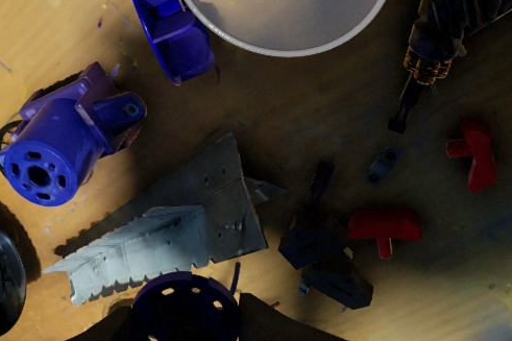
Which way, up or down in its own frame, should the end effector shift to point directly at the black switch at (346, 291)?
down
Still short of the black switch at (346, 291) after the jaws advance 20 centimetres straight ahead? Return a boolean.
false
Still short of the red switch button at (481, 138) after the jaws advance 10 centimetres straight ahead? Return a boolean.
false
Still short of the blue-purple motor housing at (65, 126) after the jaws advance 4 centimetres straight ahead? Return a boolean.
true
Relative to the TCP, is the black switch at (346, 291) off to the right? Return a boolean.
true
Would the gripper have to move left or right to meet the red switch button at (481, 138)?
right
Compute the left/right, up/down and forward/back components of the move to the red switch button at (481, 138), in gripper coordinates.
right: 9.8 centimetres, then up: 2.3 centimetres, then forward: 7.4 centimetres
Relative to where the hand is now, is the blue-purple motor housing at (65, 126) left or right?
left
